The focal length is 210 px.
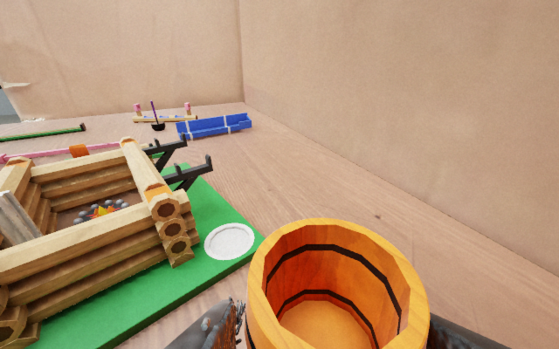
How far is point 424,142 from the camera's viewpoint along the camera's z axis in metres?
0.268

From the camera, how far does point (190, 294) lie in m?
0.171

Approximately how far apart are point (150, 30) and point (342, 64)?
2.415 ft

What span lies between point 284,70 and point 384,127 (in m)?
0.348

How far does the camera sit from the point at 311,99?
0.474 metres

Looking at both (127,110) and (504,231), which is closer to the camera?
(504,231)

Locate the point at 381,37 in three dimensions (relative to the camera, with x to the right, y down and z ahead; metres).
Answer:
(0.140, -0.188, 0.293)

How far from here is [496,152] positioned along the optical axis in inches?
8.16

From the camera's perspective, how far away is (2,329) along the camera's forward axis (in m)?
0.126

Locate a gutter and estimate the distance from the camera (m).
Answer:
[227,123], 0.567 m

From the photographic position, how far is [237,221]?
0.792 feet

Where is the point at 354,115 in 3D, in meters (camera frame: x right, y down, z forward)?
(0.129, -0.102, 0.368)

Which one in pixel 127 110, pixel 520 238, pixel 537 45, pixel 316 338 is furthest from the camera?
pixel 127 110

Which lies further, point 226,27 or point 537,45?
point 226,27

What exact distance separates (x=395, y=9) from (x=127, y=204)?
417 millimetres

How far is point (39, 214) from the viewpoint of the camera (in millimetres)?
216

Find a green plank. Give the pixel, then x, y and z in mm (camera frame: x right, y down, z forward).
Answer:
[24, 135], at (-644, -98, 537)

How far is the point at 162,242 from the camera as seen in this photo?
0.600 feet

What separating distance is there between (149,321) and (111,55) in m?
0.901
